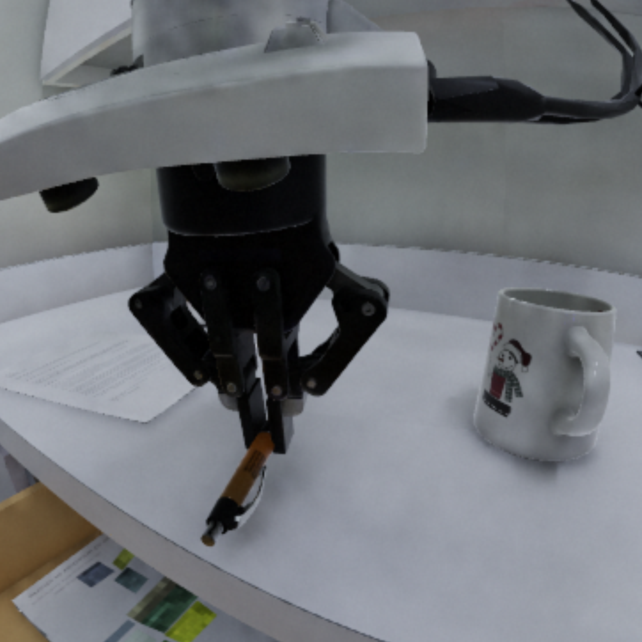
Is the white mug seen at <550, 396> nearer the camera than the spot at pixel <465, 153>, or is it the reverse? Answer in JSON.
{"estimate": "white mug seen at <550, 396>"}

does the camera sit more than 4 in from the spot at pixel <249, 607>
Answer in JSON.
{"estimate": true}

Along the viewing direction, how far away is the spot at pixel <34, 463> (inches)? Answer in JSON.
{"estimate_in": 11.1}

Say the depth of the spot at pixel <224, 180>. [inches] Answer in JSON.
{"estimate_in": 4.1}

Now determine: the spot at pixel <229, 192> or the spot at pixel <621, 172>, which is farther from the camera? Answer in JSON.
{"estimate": "spot at pixel <621, 172>"}

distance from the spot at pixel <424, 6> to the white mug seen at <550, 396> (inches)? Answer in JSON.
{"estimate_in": 26.1}

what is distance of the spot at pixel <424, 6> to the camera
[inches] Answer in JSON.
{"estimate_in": 22.7}

